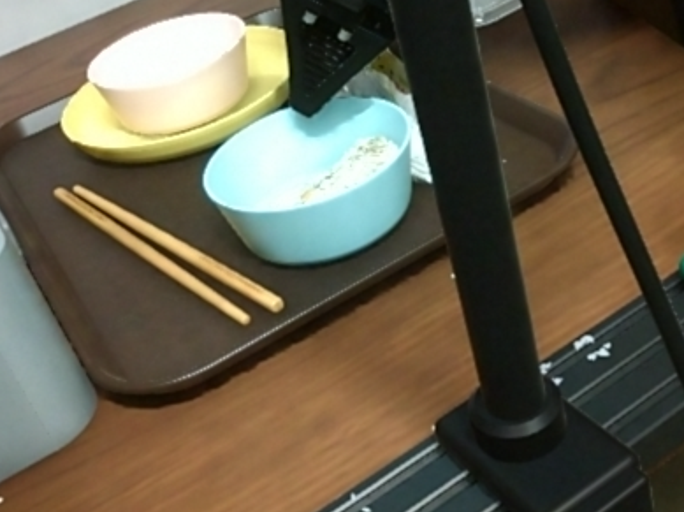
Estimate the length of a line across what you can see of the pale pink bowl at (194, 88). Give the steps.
Actual size ≈ 10.5 cm
Opposite edges: (104, 99), (245, 51)
Size in the image = √((245 − 104)² + (99 − 51)²) = 149 px
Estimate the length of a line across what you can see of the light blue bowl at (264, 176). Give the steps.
Actual size ≈ 10.6 cm
Opposite edges: (218, 207), (411, 160)
Size in the image = √((411 − 218)² + (207 − 160)²) = 199 px
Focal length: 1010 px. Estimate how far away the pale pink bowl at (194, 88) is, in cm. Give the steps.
Depth = focal length × actual size ÷ size in the image = 1010 × 10.5 ÷ 149 = 71.2 cm
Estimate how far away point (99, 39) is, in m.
0.964
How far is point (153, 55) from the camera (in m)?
0.795
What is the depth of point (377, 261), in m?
0.540
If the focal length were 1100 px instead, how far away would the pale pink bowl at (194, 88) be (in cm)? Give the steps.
Depth = focal length × actual size ÷ size in the image = 1100 × 10.5 ÷ 149 = 77.5 cm
